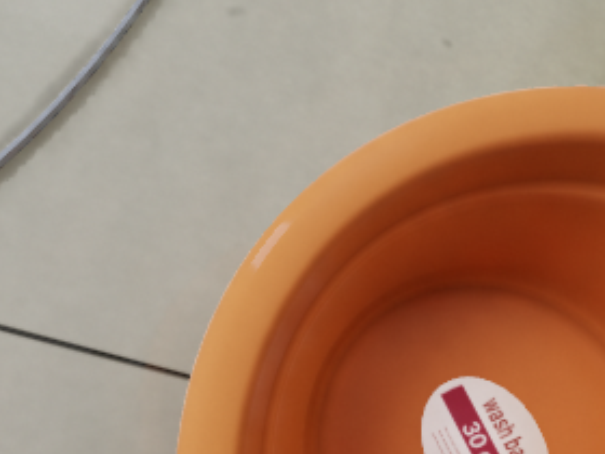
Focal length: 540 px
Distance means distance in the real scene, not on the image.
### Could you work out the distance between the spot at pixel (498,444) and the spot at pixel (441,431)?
1.2 inches

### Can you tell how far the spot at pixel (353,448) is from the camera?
11.4 inches

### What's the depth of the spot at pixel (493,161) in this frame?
8.9 inches

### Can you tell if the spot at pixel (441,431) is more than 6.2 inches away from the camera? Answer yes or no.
Yes

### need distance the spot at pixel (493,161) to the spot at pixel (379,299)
4.1 inches

